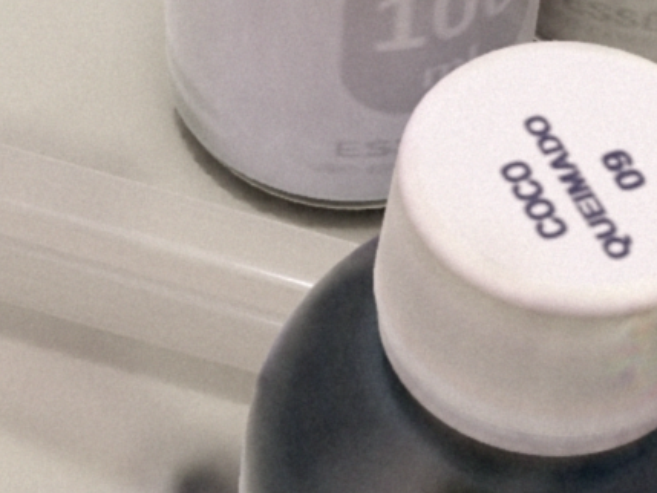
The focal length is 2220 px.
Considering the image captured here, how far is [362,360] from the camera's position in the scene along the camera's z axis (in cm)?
18.6

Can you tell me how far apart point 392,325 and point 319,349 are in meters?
0.017

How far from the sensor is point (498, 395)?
16.9 cm

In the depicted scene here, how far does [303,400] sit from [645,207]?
0.038 meters

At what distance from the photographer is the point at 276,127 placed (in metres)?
0.279

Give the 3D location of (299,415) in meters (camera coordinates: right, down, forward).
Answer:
(-0.002, 0.014, 0.188)

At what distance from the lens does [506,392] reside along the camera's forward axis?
16.8 centimetres

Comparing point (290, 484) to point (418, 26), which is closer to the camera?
point (290, 484)

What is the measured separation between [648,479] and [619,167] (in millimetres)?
28

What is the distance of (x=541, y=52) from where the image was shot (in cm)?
17.5

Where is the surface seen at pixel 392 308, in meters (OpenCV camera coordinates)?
(0.005, 0.005, 0.173)

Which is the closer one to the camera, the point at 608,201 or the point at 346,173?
the point at 608,201

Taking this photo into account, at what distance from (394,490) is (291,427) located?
0.012m

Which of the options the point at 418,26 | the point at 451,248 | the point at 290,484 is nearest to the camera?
the point at 451,248

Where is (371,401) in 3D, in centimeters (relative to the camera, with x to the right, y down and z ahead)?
(0.4, 1.3, 18.3)

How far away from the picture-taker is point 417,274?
0.548 ft

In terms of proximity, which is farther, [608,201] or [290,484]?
[290,484]

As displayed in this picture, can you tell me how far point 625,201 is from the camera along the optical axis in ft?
0.543

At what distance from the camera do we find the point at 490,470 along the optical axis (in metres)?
0.178

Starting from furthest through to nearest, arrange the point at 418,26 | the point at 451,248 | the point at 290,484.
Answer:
the point at 418,26
the point at 290,484
the point at 451,248

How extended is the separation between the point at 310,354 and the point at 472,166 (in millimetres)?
30

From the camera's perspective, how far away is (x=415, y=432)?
181mm
